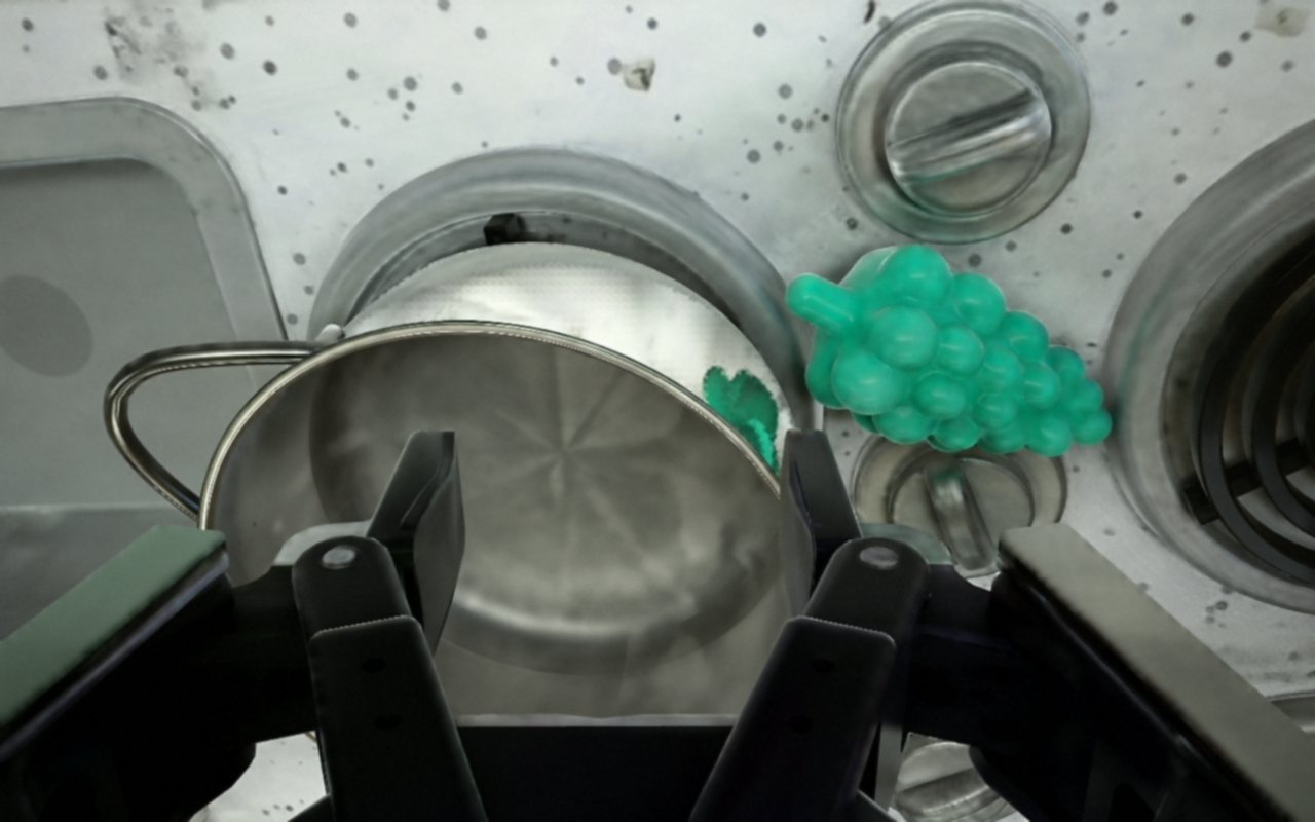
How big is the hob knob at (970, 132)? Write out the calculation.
Real size ≈ 3.3 cm
Opposite edges: (891, 172), (1043, 96)
Apparent size = √((1043 − 891)² + (172 − 96)²) = 170 px
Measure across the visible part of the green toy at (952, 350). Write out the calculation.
Real size ≈ 4.0 cm
Opposite edges: (904, 443), (990, 279)
Apparent size = √((990 − 904)² + (443 − 279)²) = 185 px
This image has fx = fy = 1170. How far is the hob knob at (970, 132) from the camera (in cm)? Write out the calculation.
Depth = focal length × real size / apparent size = 1170 × 3.3 / 170 = 22.7 cm
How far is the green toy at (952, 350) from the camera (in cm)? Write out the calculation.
Depth = focal length × real size / apparent size = 1170 × 4.0 / 185 = 25.3 cm
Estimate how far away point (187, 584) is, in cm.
13.3
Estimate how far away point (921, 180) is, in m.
0.247
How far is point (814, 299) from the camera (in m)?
0.252
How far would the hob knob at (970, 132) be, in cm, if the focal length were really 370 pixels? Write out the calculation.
Depth = focal length × real size / apparent size = 370 × 3.3 / 170 = 7.2 cm
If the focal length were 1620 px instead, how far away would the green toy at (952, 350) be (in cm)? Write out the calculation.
Depth = focal length × real size / apparent size = 1620 × 4.0 / 185 = 35.0 cm
